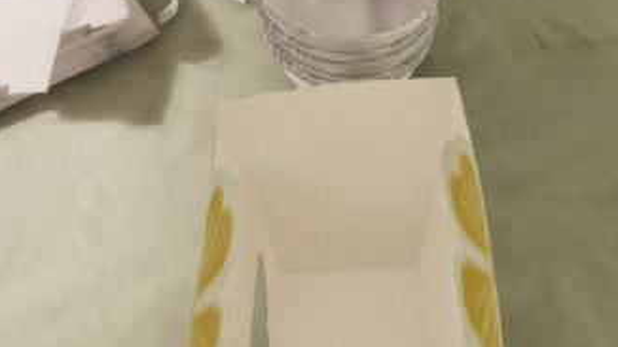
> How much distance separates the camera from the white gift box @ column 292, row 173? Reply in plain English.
147 mm.
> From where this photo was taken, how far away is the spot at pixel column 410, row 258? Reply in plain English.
Somewhere near 203 mm.
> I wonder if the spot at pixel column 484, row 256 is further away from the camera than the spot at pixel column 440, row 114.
No
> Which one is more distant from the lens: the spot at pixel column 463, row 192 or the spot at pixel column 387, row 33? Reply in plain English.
The spot at pixel column 387, row 33 is more distant.
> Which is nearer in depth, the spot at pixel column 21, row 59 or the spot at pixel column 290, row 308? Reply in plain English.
It's the spot at pixel column 290, row 308.
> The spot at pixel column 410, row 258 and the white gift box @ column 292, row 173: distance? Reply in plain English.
76 mm or so.
